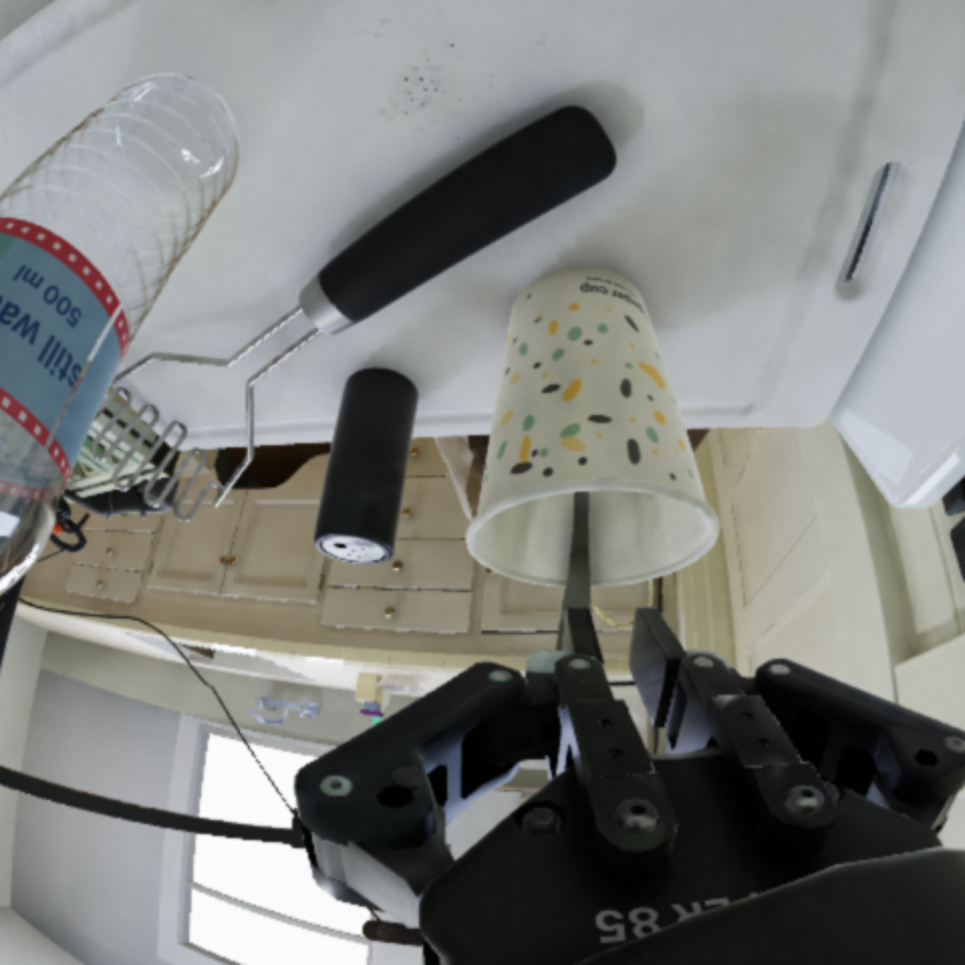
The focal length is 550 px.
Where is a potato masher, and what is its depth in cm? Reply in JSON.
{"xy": [569, 140], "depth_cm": 14.8}
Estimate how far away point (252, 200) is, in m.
0.183
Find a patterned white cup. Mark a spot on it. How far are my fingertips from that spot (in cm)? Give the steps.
Where the fingertips would meet: pixel (607, 636), depth ~ 16.4 cm
Patterned white cup: pixel (587, 349), depth ~ 18.1 cm
Ahead = object depth - fingertip depth = 18.1 - 16.4 = 1.7 cm
Right of the fingertips ~ -0.4 cm
Down from the fingertips ~ -9.3 cm
Straight-line distance = sqrt(ahead**2 + right**2 + down**2) = sqrt(1.7**2 + (-0.4)**2 + (-9.3)**2) = 9.5 cm
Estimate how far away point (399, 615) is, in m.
1.472
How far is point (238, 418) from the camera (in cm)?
31.3
